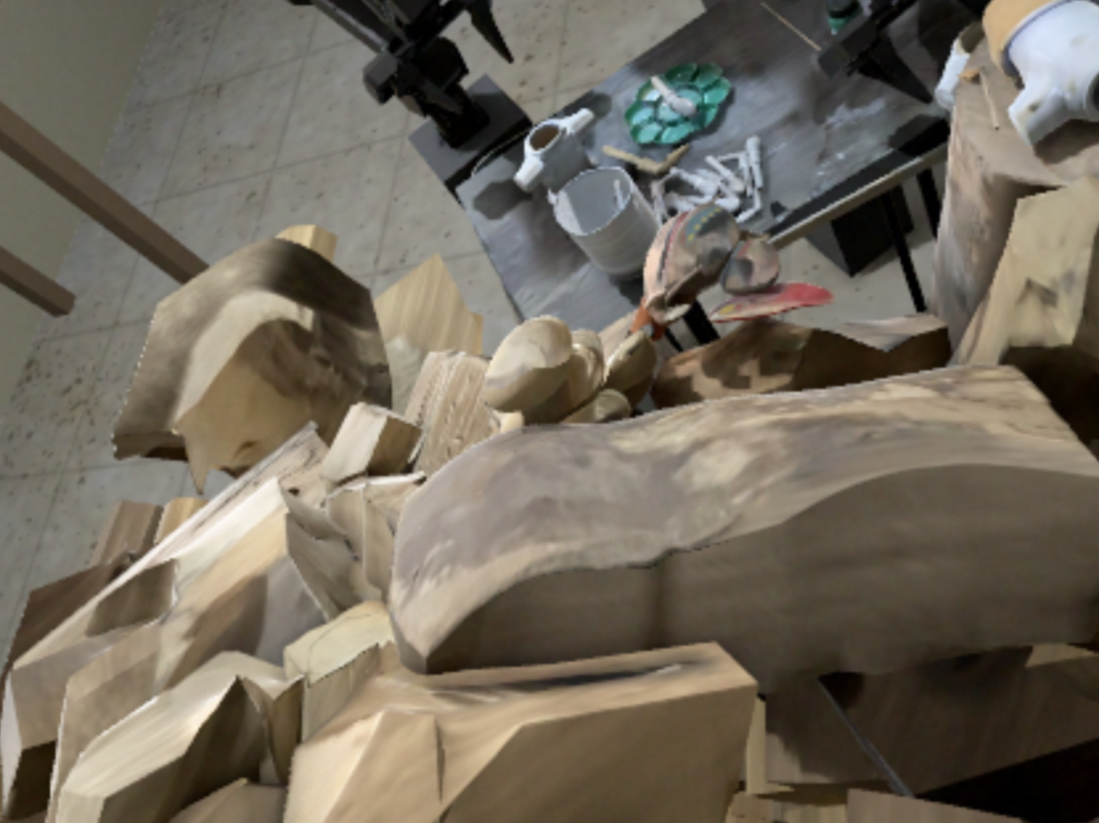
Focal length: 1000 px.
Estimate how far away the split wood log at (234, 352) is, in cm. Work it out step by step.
Physical span ≈ 24.9 cm
Edges: (205, 270), (270, 452)
Span in pixels = sqrt((270 - 205)^2 + (452 - 270)^2) = 193 px
Distance = focal length * physical span / span in pixels = 1000 * 24.9 / 193 = 129.0 cm
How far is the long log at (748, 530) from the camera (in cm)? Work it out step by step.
Physical span ≈ 19.7 cm
Edges: (730, 397), (771, 692)
Span in pixels = sqrt((771 - 730)^2 + (692 - 397)^2) = 298 px
Distance = focal length * physical span / span in pixels = 1000 * 19.7 / 298 = 66.1 cm
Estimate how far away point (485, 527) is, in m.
0.661
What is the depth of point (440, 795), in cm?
57.3
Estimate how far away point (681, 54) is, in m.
1.198
